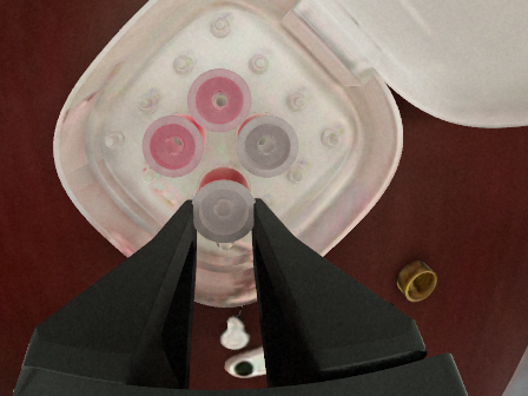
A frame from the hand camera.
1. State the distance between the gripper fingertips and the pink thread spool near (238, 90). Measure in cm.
4.5
